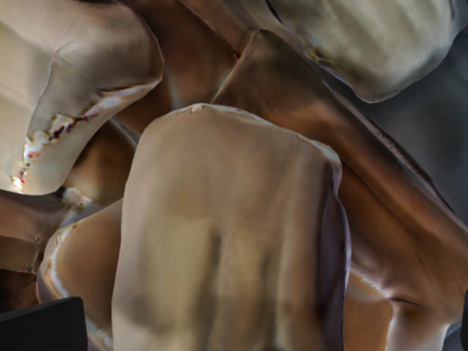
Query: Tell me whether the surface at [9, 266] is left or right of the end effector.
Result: left
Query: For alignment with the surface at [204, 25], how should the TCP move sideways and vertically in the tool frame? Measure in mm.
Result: 23mm left / 71mm up
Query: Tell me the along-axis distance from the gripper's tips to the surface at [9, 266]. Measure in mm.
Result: roughly 53mm
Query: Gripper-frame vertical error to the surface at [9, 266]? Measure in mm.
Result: 12mm down
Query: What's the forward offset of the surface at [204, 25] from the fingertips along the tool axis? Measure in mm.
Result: roughly 61mm
